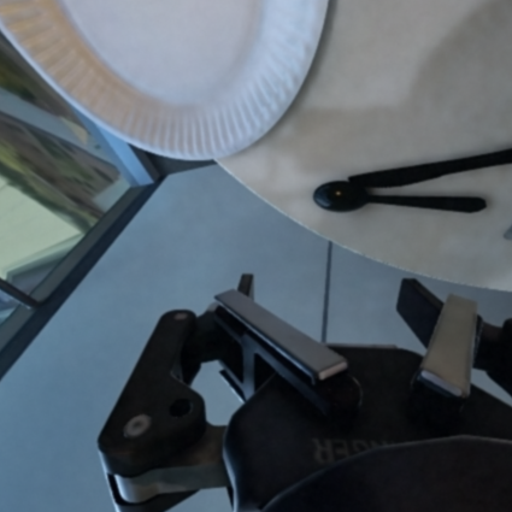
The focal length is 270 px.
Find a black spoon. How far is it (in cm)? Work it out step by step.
Pixel: (341, 190)
Edge pixels: (313, 196), (478, 196)
Apparent size = 478 - 313 = 165 px
Physical size: about 14.1 cm
Distance = focal length * physical size / apparent size = 270 * 14.1 / 165 = 23.1 cm
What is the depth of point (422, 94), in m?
0.186
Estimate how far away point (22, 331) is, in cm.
96.9
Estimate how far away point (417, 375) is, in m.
0.072
